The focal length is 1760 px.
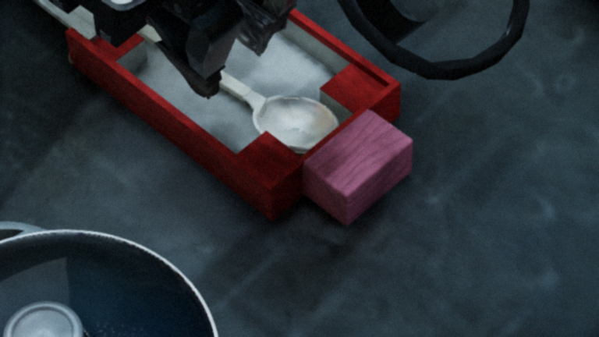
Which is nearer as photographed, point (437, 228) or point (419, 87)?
point (437, 228)

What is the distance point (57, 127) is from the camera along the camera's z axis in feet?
2.426

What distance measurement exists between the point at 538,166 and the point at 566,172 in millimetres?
12

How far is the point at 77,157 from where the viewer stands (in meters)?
0.729

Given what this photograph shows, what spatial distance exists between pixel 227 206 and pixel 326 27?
0.106 metres

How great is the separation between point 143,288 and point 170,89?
0.155m

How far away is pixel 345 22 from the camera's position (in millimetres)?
774

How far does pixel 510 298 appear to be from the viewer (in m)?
0.683

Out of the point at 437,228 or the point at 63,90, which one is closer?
the point at 437,228

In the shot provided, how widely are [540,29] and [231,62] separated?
136 mm

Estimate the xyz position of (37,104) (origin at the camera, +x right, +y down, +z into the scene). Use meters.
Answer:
(-0.111, -0.027, 0.748)

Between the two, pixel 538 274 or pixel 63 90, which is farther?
pixel 63 90

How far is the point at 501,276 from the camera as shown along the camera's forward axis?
689 millimetres

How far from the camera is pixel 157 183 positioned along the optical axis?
28.36 inches

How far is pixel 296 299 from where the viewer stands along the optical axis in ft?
2.245

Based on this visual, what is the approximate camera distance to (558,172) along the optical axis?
28.38 inches

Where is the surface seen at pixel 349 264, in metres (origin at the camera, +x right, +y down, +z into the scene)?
(0.020, 0.038, 0.694)

